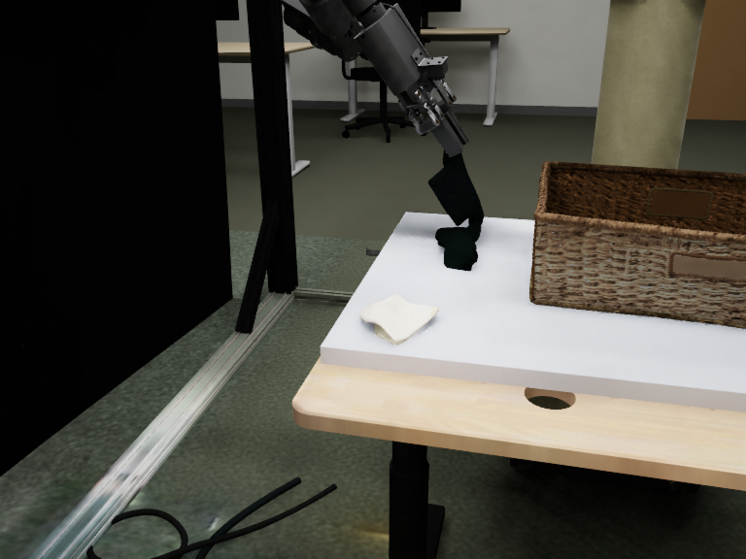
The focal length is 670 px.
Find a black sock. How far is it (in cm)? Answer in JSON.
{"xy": [455, 181], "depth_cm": 100.1}
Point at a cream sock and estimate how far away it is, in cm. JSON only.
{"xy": [394, 311], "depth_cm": 77.4}
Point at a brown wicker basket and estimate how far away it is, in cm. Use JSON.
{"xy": [694, 269], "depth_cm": 73.7}
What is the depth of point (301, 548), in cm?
127.3
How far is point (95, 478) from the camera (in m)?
1.467
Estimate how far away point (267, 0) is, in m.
1.926
